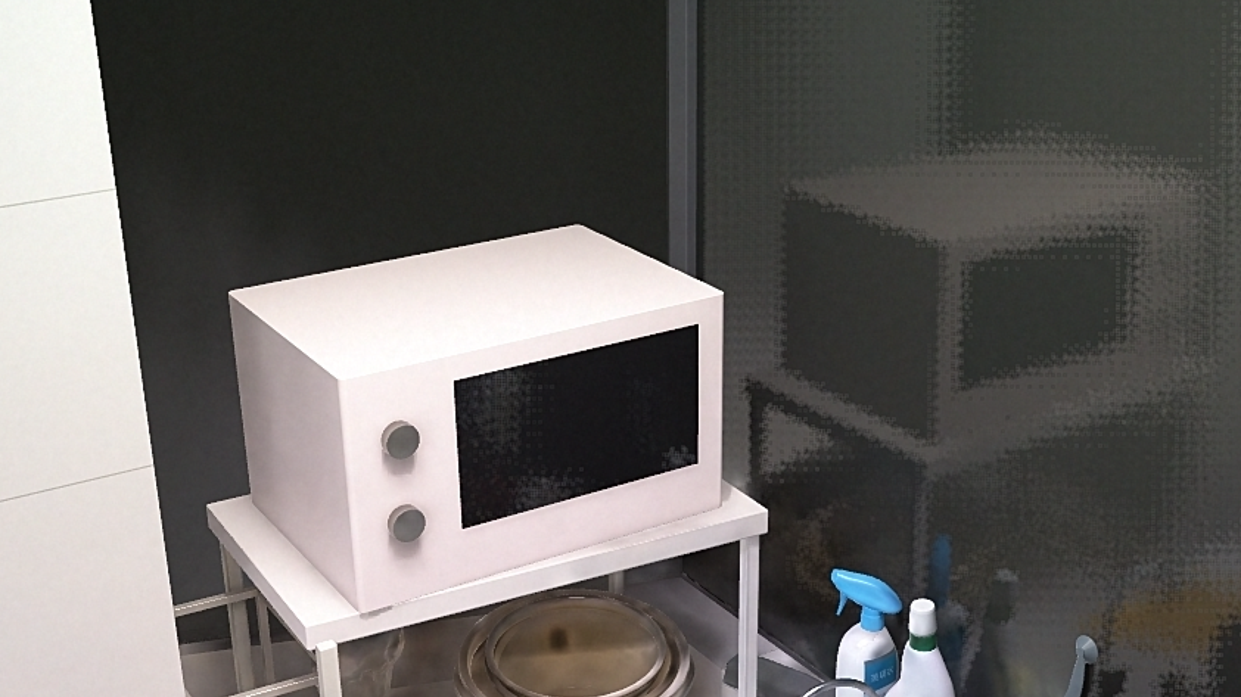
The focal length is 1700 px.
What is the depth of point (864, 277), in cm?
204.5
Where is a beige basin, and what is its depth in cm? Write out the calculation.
Pixel: (590, 641)
Edge pixels: (484, 652), (666, 652)
Apparent size = 666 - 484 = 182 px
Real size ≈ 24.3 cm
Depth = focal length * real size / apparent size = 1700 * 24.3 / 182 = 227.0 cm
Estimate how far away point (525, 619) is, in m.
2.386
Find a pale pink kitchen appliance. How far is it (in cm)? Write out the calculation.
Pixel: (525, 457)
Edge pixels: (247, 461), (722, 370)
Apparent size = sqrt((722 - 247)^2 + (461 - 370)^2) = 484 px
Real size ≈ 58.5 cm
Depth = focal length * real size / apparent size = 1700 * 58.5 / 484 = 205.5 cm
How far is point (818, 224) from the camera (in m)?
2.099
